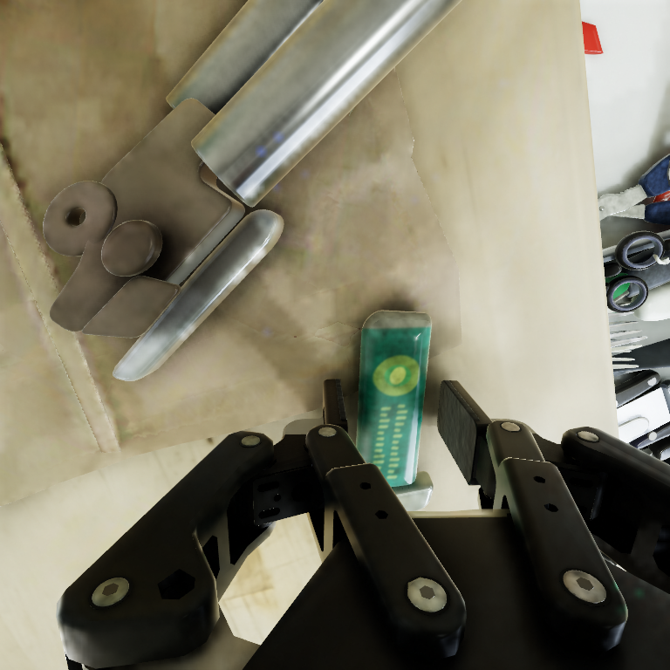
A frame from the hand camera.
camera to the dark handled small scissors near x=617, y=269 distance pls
30.4cm
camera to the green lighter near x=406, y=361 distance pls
14.9cm
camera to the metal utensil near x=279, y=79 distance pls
9.8cm
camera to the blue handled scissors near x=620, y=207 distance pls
33.1cm
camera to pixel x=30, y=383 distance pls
15.6cm
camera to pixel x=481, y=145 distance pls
14.3cm
